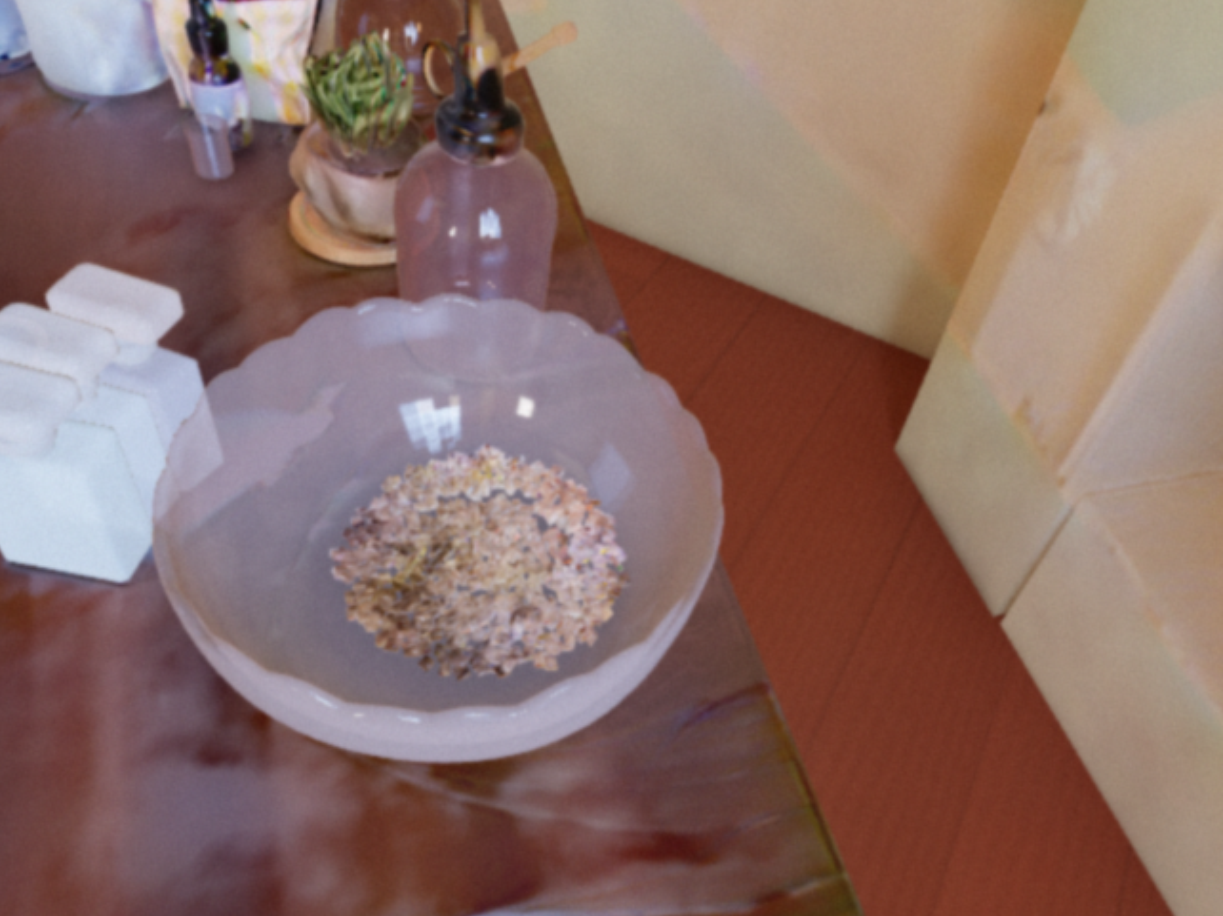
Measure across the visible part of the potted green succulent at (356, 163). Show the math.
Real size ≈ 10.5 cm
Opposite edges: (347, 237), (374, 30)
Size in pixels = √((374 - 347)² + (237 - 30)²) = 209 px
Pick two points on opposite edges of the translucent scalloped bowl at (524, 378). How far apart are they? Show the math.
Real size ≈ 19.3 cm
Opposite edges: (154, 527), (721, 527)
Size in pixels = 721 - 154 = 567 px
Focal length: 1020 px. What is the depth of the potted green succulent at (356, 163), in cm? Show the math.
Distance = focal length × real size / size in pixels = 1020 × 10.5 / 209 = 51.2 cm
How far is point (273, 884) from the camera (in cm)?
33.2
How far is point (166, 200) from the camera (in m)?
0.553
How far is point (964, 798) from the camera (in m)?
1.185
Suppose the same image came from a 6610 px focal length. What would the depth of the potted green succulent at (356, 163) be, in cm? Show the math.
Distance = focal length × real size / size in pixels = 6610 × 10.5 / 209 = 332.1 cm
